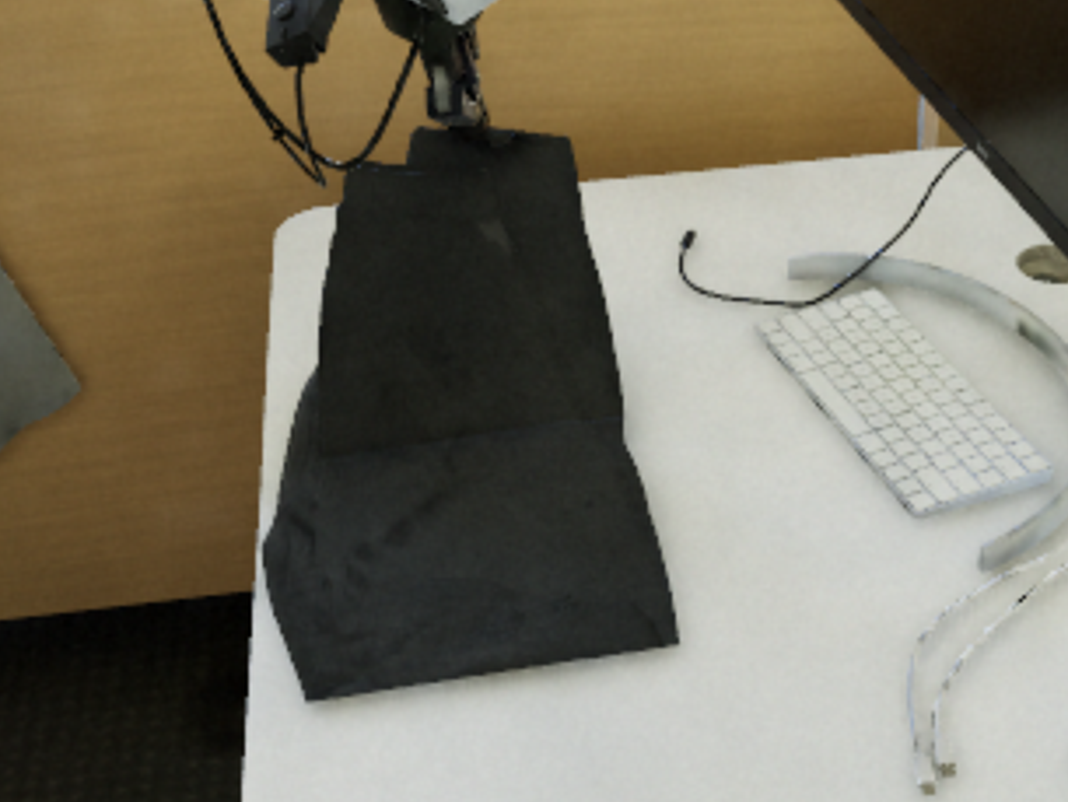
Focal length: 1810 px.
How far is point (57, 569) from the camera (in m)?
1.95
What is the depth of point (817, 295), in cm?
151.5
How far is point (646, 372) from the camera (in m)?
1.43
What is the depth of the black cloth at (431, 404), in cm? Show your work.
True span: about 25.2 cm
Endpoints: (291, 426), (619, 375)
Span in pixels = sqrt((619 - 291)^2 + (426 - 375)^2) = 332 px
Distance = focal length * true span / span in pixels = 1810 * 25.2 / 332 = 137.4 cm
